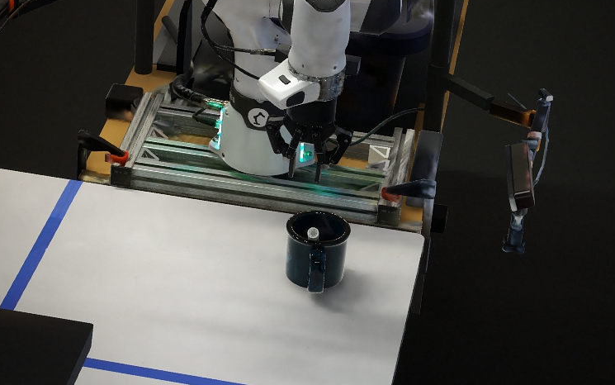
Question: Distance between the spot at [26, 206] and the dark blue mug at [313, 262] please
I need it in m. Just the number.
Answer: 0.54

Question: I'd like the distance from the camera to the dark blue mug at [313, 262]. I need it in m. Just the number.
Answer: 3.26

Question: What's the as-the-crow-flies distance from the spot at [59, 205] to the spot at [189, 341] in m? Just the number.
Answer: 0.44

